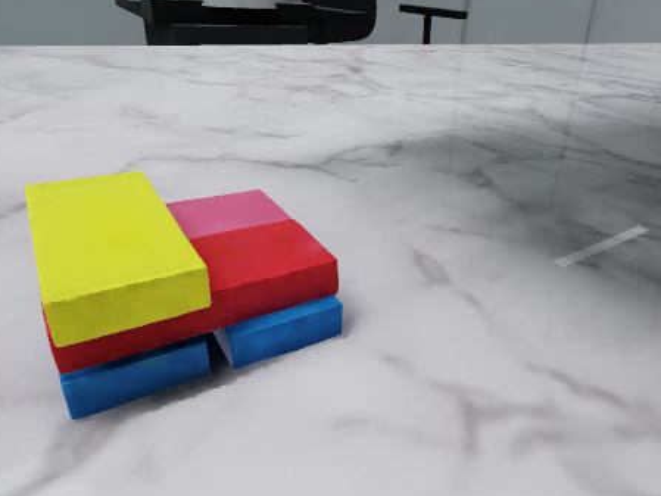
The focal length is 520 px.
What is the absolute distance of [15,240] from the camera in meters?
0.129

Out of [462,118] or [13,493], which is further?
[462,118]

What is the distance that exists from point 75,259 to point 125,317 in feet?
0.038

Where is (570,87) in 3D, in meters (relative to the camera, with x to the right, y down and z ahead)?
(0.159, -0.106, 0.324)

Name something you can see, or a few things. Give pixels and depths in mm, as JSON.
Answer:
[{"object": "yellow block", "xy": [130, 273], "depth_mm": 75}, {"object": "blue block", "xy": [301, 333], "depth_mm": 91}]

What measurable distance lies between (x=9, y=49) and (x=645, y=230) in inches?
14.78

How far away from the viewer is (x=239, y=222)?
0.107 m

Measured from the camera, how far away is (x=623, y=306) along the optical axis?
0.102 metres

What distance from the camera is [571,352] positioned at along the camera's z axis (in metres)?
0.090

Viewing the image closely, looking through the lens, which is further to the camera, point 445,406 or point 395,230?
point 395,230

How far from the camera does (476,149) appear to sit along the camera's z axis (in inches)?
7.80

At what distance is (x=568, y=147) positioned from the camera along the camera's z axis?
0.667 ft

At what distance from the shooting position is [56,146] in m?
0.189

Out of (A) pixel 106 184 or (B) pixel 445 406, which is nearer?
(B) pixel 445 406

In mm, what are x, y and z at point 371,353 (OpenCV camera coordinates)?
(8, 18, 91)

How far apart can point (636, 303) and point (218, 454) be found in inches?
3.41

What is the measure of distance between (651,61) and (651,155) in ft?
1.183

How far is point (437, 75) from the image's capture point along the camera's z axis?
341mm
